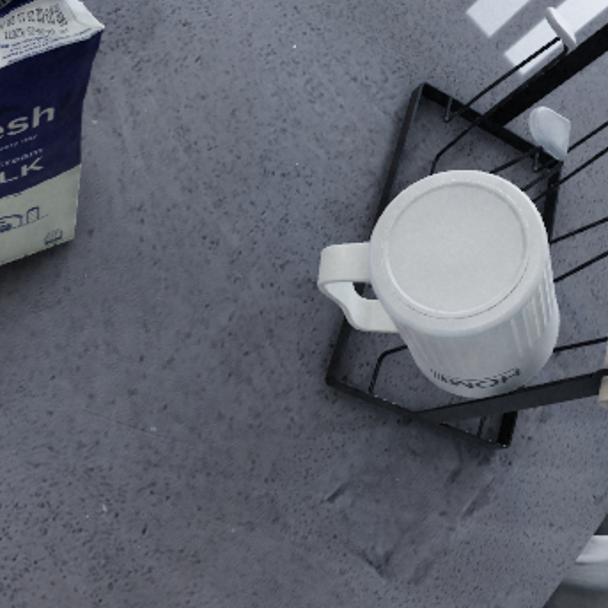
- the white ribbed mug seen at (444, 272)_width: 7.3 cm
- the white ribbed mug seen at (444, 272) distance to camera: 27.6 cm
